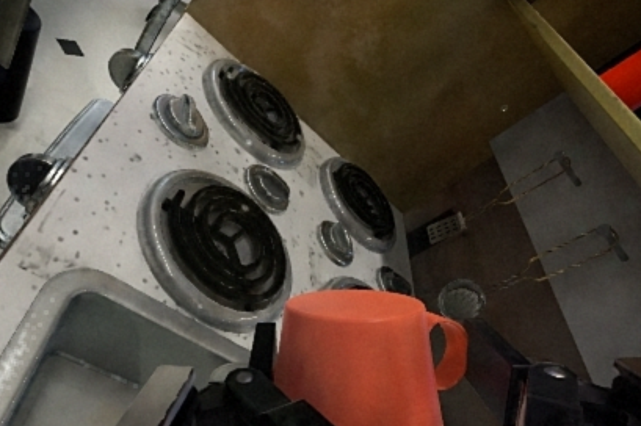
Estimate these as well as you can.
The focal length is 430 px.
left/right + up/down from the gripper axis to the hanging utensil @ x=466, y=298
Right 5.3 inches, down 2.9 inches.
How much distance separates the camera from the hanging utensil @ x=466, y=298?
15.6 inches.
